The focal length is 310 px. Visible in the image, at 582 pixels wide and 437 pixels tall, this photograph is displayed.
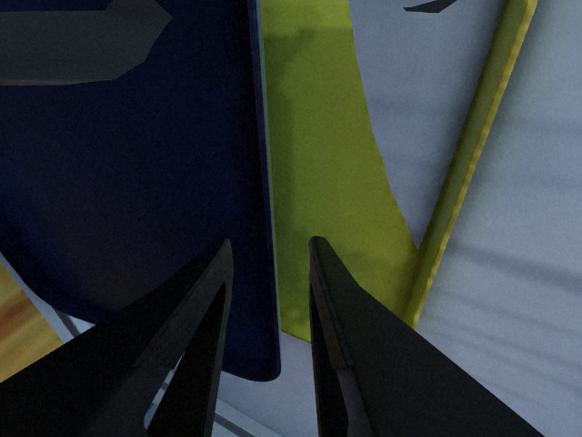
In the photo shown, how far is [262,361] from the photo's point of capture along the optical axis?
209mm

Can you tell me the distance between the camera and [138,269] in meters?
0.196

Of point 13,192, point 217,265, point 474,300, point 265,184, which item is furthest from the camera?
point 13,192

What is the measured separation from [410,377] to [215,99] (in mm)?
102

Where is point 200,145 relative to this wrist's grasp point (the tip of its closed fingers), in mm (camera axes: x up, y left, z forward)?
(40, 29, 17)

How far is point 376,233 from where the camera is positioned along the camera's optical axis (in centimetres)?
14.7

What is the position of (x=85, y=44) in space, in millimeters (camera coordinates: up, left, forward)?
(8, 10, 15)

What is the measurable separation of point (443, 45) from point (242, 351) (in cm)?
20.3

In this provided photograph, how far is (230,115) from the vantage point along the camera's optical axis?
0.111 meters

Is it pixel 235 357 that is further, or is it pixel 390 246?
pixel 235 357

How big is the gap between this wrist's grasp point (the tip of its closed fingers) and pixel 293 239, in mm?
69

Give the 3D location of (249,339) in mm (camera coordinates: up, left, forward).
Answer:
(-77, 27, 200)

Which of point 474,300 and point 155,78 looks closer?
point 155,78

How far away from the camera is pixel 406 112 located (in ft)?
0.367

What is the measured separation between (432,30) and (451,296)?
113 millimetres

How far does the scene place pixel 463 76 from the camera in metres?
0.098

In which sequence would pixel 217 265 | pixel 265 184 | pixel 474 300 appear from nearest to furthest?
1. pixel 217 265
2. pixel 265 184
3. pixel 474 300

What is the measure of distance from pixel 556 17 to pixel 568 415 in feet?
0.600

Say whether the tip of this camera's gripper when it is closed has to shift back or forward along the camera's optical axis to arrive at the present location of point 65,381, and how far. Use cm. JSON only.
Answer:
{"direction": "back", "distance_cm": 6.4}

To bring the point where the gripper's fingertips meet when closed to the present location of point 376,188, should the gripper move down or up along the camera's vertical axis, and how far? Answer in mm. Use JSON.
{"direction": "up", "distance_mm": 24}

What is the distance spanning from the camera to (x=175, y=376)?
83 mm

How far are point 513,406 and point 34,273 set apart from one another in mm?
337

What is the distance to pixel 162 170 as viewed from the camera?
0.139 m

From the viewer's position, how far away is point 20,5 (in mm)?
114

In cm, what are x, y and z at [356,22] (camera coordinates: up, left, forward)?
(6.5, -2.2, 10.4)

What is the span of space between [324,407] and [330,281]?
3.5 cm
